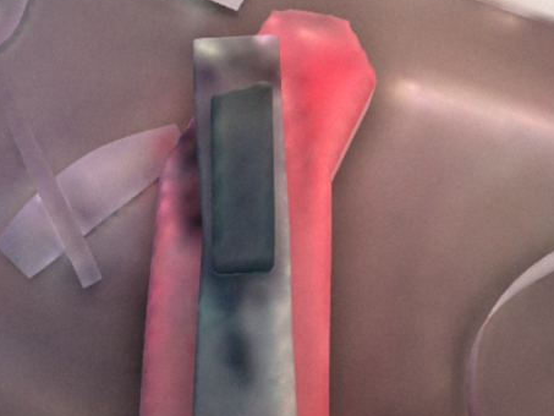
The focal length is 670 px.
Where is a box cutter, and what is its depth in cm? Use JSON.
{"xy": [272, 387], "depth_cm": 10.5}
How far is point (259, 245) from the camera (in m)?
0.11
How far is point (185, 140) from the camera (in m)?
0.12
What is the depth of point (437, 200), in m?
0.14
